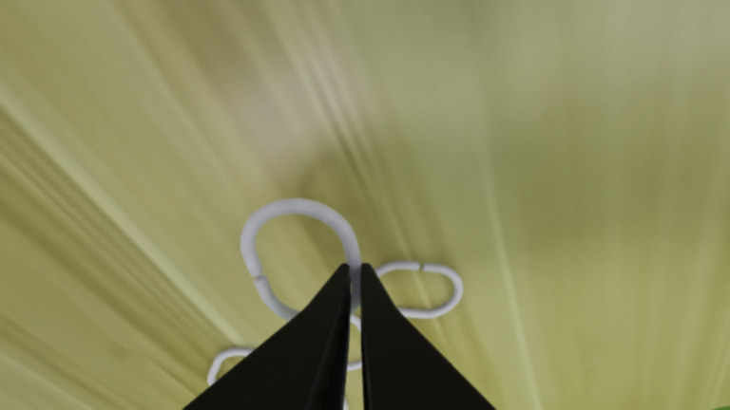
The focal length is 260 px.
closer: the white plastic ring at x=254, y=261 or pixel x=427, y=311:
the white plastic ring at x=254, y=261
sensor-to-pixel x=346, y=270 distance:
8 cm
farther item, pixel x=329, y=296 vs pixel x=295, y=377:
pixel x=329, y=296
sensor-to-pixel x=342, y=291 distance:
7 cm
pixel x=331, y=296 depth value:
6 cm
